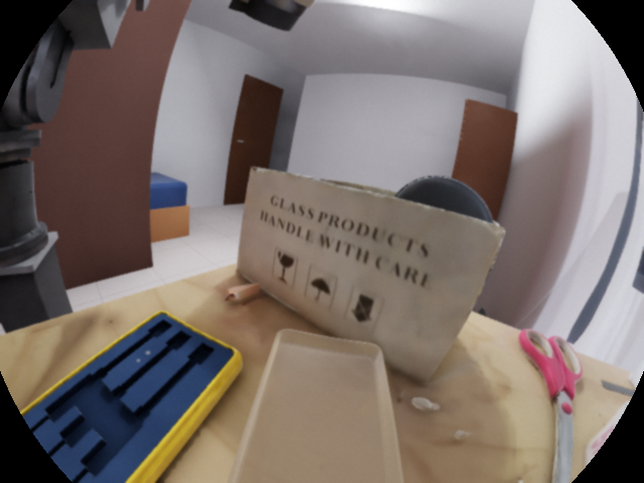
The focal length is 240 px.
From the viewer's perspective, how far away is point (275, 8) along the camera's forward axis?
0.869 feet

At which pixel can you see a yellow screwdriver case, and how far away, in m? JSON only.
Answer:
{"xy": [165, 457], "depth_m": 0.046}

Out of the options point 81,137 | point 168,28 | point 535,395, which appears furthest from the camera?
point 168,28

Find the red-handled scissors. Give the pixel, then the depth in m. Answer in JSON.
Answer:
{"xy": [549, 366], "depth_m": 0.110}

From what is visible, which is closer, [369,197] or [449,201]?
[369,197]

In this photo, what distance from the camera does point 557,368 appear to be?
0.350 ft

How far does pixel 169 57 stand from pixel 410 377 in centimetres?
180.6

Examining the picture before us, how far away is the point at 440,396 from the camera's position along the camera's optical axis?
10.6cm

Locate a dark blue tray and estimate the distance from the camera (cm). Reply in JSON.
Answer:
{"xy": [126, 419], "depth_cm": 5.3}

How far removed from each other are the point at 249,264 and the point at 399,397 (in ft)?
0.489

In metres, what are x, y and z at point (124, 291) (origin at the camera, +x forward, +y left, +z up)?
(1.088, 1.207, -0.304)

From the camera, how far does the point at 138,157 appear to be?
3.626 feet

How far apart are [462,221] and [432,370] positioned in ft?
0.278

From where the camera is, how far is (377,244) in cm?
12.6

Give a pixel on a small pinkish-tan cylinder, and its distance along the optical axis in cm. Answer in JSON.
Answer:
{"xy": [243, 291], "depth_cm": 16.5}

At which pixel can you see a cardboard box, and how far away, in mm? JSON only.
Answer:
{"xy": [427, 294], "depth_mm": 113}

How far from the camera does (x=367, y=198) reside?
0.419 feet

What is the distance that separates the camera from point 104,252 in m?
1.071

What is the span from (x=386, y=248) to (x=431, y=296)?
3.5 cm

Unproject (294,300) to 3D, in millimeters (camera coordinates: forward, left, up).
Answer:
(166, 20, -42)

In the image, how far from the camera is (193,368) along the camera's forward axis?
0.285ft

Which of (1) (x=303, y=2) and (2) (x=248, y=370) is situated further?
(1) (x=303, y=2)
